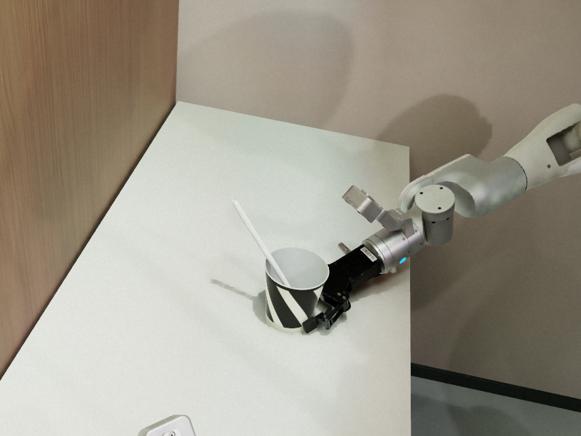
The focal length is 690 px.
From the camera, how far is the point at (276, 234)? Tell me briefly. The depth is 1134 millimetres.
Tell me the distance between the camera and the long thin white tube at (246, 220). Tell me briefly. Estimated at 898 millimetres.
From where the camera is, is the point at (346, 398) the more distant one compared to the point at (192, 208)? no
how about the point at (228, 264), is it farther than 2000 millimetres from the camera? no
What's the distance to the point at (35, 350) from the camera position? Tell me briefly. 868 millimetres.
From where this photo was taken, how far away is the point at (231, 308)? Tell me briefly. It's about 977 millimetres away.
